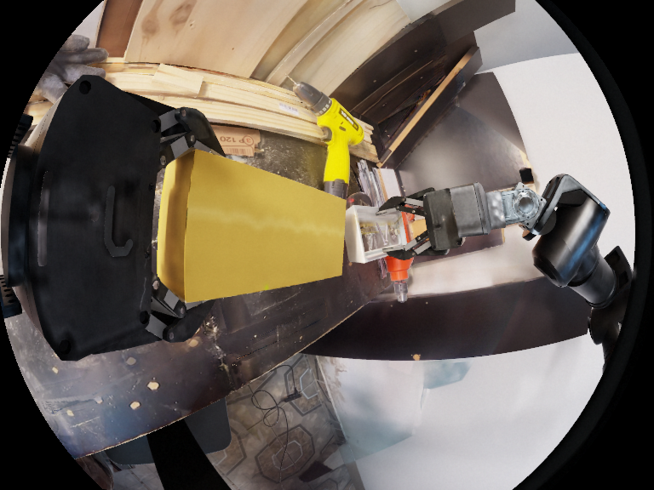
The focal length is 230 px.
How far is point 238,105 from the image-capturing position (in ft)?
0.869

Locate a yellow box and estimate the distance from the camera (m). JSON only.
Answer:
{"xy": [237, 223], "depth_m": 0.131}

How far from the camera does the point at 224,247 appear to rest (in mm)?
124

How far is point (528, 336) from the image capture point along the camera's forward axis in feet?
1.622

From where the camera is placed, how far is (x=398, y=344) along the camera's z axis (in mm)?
742

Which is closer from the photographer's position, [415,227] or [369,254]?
[369,254]

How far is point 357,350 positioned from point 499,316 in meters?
0.545

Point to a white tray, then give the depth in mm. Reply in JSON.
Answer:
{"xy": [364, 233], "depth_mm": 330}

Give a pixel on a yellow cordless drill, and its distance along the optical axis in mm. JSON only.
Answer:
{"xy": [341, 134], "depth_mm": 391}

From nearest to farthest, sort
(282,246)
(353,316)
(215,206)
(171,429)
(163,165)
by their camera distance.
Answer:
1. (163,165)
2. (215,206)
3. (282,246)
4. (171,429)
5. (353,316)

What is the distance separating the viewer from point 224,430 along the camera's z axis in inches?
26.27

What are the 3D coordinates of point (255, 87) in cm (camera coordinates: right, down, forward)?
(-11.2, -24.6, 28.5)

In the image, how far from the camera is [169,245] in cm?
11.6

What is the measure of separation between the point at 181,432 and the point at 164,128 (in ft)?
2.568

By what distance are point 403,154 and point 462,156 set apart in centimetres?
18.9

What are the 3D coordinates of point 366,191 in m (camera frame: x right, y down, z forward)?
(0.094, -0.127, 0.529)

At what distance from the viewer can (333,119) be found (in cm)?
36.9

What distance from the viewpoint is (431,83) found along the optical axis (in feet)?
1.619

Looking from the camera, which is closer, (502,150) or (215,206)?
(215,206)

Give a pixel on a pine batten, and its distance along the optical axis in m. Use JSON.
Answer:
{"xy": [230, 94], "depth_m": 0.250}

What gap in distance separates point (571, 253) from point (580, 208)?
0.178ft
